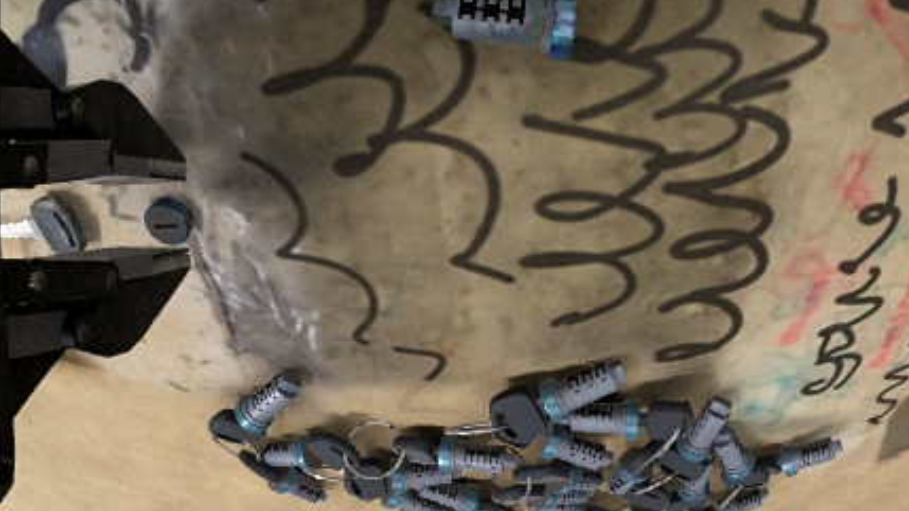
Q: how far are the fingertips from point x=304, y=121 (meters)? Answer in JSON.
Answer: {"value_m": 0.054}
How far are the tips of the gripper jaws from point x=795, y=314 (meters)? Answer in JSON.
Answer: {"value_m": 0.234}
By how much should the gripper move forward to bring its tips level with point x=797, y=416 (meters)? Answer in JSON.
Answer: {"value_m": 0.097}
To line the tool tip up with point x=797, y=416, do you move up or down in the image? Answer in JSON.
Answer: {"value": "down"}
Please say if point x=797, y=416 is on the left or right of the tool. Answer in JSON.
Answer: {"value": "right"}
